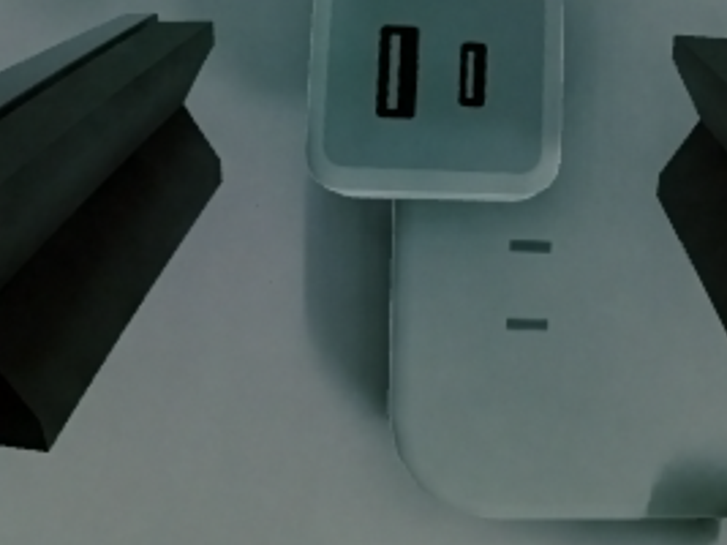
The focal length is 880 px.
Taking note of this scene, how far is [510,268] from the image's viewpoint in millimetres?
139

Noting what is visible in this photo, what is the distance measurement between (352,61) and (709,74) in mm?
50

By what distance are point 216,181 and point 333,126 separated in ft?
0.058

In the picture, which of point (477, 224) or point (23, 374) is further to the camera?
point (477, 224)

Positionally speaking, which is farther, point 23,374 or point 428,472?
point 428,472

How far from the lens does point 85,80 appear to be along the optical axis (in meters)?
0.078

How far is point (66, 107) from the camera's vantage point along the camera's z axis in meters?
0.070

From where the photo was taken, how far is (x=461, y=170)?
0.114 metres

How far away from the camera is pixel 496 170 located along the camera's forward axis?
11.3cm

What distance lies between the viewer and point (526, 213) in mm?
138

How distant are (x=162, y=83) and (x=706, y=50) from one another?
0.059m

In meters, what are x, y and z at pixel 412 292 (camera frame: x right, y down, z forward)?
(0.008, 0.003, 0.140)

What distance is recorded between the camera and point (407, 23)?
114mm

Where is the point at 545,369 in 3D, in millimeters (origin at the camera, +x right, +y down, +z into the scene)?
(29, 16, 139)

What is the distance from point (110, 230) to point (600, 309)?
0.085 meters

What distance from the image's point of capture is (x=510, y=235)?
0.138m
